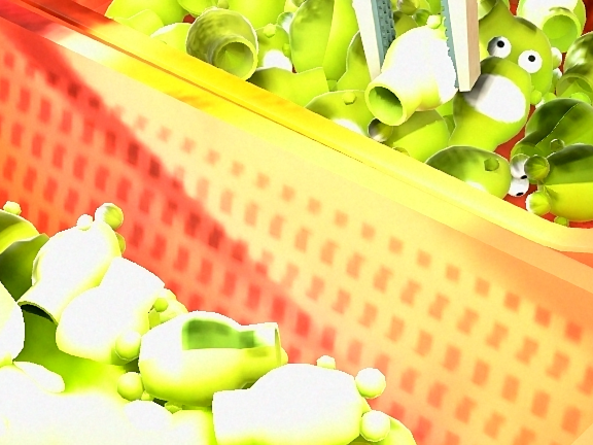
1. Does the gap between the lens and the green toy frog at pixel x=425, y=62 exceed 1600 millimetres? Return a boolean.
false
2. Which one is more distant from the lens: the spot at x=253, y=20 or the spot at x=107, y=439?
spot at x=253, y=20
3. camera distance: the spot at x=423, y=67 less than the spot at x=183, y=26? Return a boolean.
true
